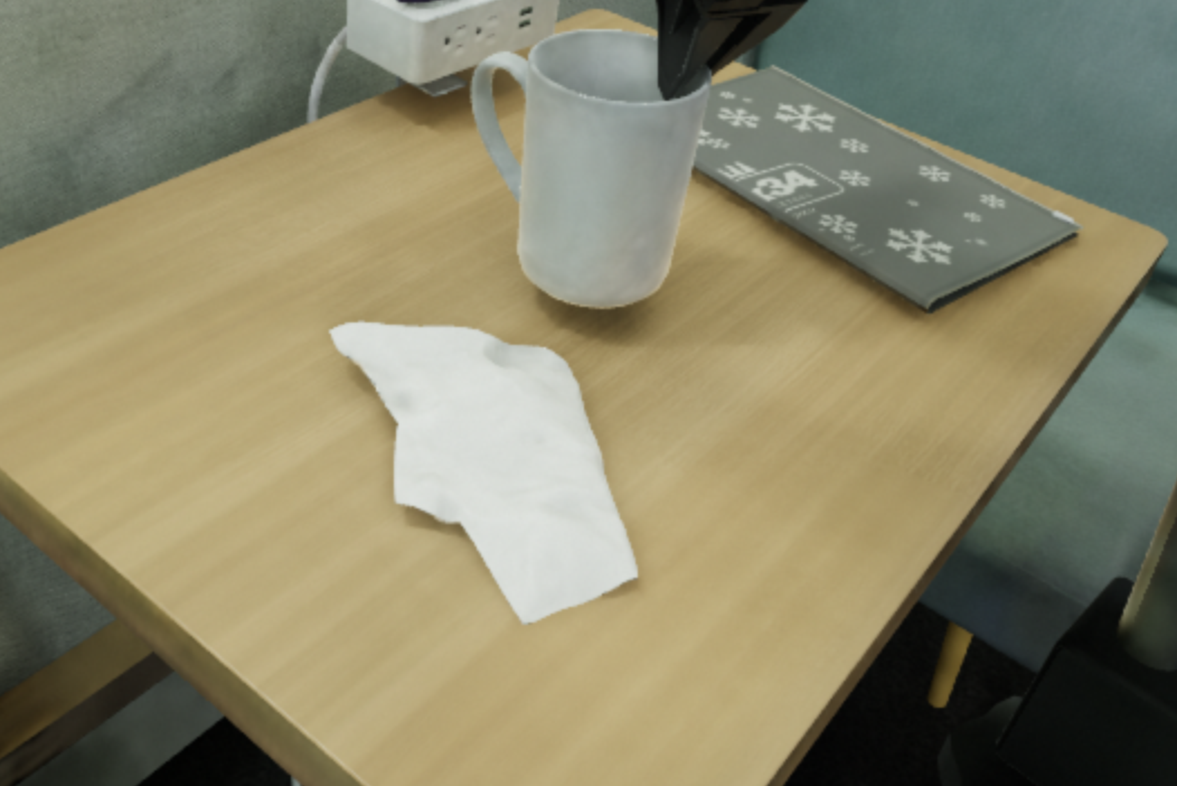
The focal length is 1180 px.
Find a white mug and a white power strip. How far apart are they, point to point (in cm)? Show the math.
White mug: at (591, 175), depth: about 56.5 cm
White power strip: at (419, 45), depth: about 74.8 cm
Gap across the image: about 14.6 cm
Depth gap = 74.8 - 56.5 = 18.3 cm
Total distance = sqrt(gap across the image^2 + depth gap^2) = sqrt(14.6^2 + 18.3^2) = 23.4 cm
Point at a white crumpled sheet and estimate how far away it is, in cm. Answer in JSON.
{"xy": [506, 444], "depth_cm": 53.7}
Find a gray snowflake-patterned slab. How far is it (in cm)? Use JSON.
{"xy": [806, 178], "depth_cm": 77.2}
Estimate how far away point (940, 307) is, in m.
0.681
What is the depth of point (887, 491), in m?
0.559
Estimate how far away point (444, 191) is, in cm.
73.5
